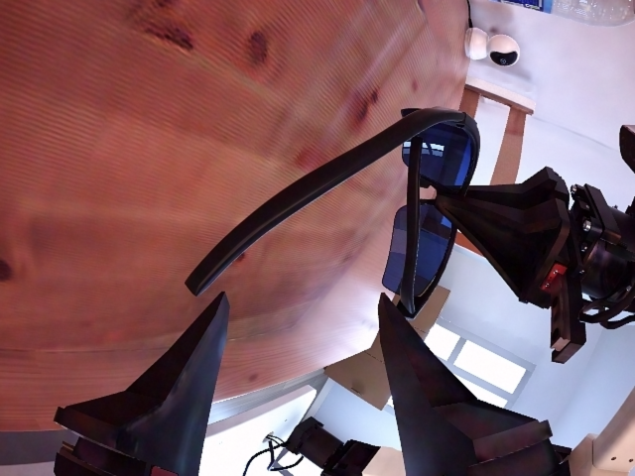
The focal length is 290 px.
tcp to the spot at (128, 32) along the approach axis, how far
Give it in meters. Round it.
0.04
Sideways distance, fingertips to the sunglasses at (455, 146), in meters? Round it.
0.08 to the right
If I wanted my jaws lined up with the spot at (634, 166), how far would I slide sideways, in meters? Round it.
0.18 to the right
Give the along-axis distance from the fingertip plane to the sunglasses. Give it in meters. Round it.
0.06
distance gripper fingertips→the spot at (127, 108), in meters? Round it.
0.12
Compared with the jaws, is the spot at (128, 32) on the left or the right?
left
